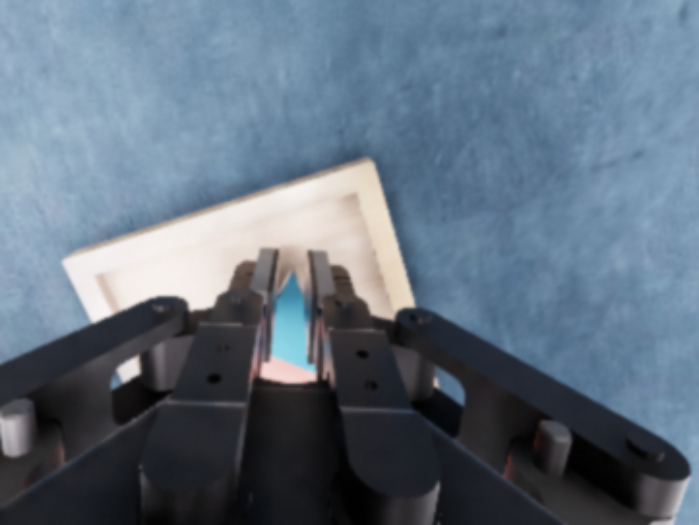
[INFO] the spot at pixel (486,452) distance to camera: 10.0 centimetres
[INFO] the spot at pixel (227,380) distance from viewpoint: 7.7 centimetres
[INFO] the spot at pixel (397,407) z distance from camera: 7.6 centimetres
